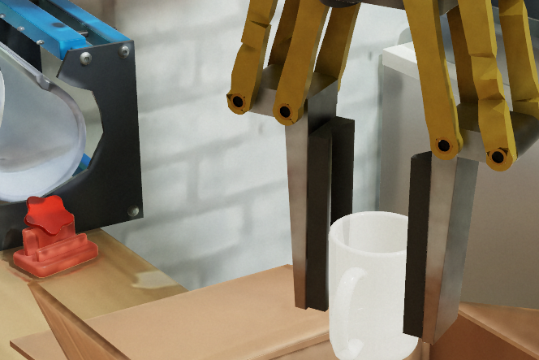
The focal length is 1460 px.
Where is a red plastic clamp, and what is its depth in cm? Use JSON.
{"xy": [57, 238], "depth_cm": 96.2}
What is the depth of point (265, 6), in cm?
47.6
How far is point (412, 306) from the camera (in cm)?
50.2
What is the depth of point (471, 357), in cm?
70.6
